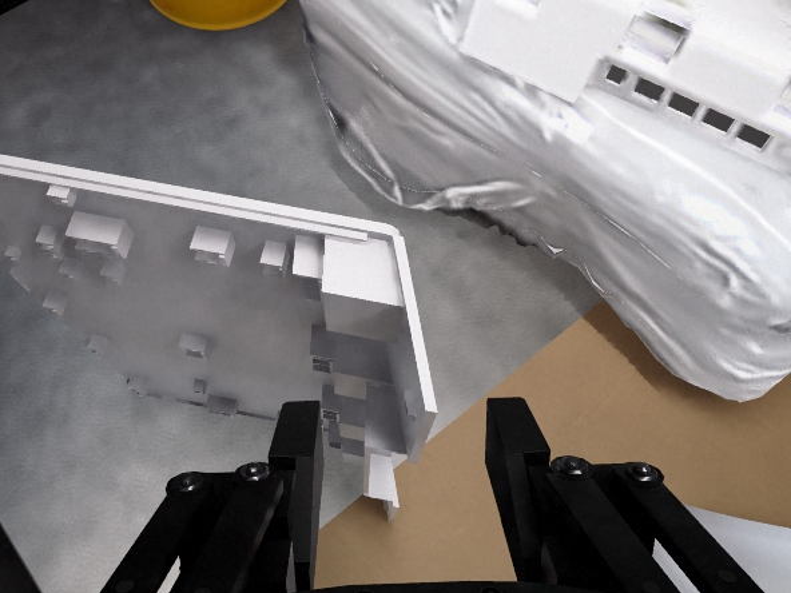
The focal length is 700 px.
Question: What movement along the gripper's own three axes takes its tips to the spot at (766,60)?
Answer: right by 15.2 cm; up by 6.2 cm; forward by 17.8 cm

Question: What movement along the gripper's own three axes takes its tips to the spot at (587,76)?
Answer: right by 9.0 cm; up by 5.4 cm; forward by 20.6 cm

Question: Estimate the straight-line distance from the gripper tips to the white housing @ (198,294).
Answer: 10.8 cm

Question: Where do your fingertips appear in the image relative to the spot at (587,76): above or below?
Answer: below

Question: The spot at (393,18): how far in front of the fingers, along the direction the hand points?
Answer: 26.6 cm

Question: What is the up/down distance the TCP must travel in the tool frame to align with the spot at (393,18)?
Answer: up by 7.8 cm

